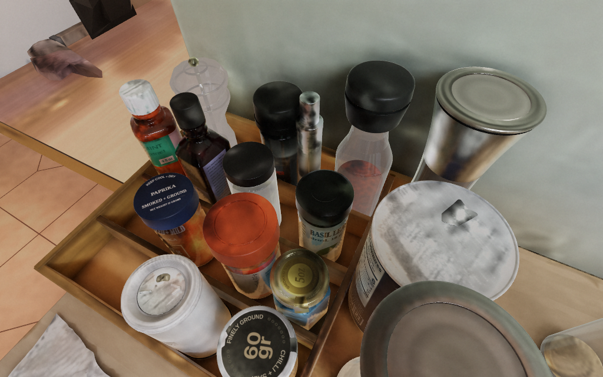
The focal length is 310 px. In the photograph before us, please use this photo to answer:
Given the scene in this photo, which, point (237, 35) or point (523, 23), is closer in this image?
point (523, 23)

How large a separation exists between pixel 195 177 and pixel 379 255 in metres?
0.210

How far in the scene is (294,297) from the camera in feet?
0.754

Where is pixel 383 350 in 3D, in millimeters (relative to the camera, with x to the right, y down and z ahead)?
(29, 58, 109)

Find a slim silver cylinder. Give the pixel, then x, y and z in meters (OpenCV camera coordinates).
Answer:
(311,119), at (0.008, -0.058, 0.259)

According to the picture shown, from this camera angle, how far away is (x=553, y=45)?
0.199m

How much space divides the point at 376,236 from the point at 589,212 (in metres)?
0.229

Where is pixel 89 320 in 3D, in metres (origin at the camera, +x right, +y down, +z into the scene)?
(-0.209, 0.130, 0.301)

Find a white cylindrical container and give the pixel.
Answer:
(150, 302)

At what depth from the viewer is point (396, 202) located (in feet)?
0.662

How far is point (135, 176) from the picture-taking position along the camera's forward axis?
34.4 cm

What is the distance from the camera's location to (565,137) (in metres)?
0.237

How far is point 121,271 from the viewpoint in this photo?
32.0 cm

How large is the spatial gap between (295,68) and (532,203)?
0.267 metres

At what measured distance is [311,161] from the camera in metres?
0.297

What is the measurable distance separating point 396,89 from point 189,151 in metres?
0.191

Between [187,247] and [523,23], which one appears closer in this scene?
[523,23]

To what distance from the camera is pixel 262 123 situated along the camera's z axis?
11.14 inches

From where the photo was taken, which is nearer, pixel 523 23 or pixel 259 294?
pixel 523 23
